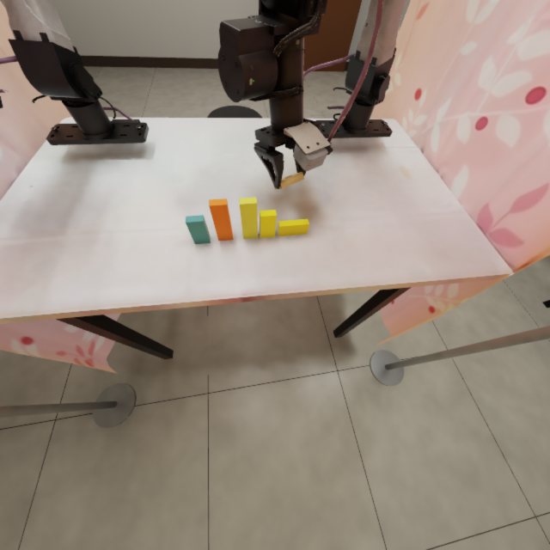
Question: what is distance of the short yellow block near (265, 232) to the camera
No need to be exact.
Answer: About 16 inches

Question: delta depth the spot at pixel (167, 374) vs the long yellow block near (251, 213)? No need to be exact.
Answer: About 24 inches

Question: Find the distance between the orange block near (216, 206) and the camera. No need to be exact.
Answer: About 13 inches

Question: For this image, determine the depth of the spot at pixel (345, 418). No need to be exact.
Answer: About 36 inches

Question: If you measured from the camera, would the teal block near (202, 234) or the spot at pixel (521, 534) be closer?
Answer: The teal block near (202, 234)

Question: Are the camera and the spot at pixel (108, 319) separated by more than 10 inches?
Answer: Yes

Question: Tell me the distance from the camera to the spot at pixel (241, 443). No need to be exact.
Answer: About 34 inches

